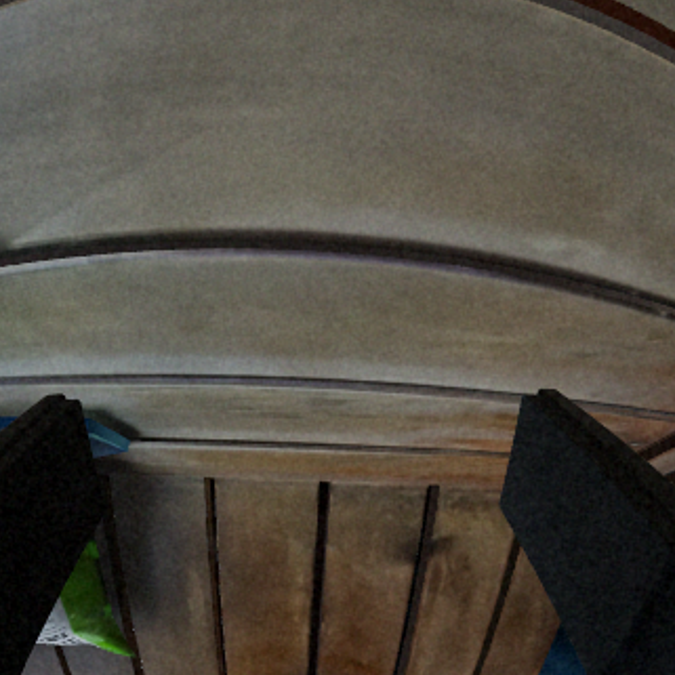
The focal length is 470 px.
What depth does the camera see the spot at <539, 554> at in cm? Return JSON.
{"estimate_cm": 6.1}

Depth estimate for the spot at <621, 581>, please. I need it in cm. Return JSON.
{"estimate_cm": 4.1}

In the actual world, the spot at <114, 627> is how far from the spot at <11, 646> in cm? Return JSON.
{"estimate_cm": 22.8}

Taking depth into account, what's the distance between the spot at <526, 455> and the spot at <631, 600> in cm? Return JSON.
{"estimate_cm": 3.3}

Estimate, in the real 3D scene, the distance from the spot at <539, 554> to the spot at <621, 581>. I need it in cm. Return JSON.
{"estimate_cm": 2.1}

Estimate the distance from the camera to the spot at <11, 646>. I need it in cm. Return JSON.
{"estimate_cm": 3.7}

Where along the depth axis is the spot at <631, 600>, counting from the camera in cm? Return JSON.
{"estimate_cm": 3.8}

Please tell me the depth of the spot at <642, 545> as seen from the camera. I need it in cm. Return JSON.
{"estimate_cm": 3.9}

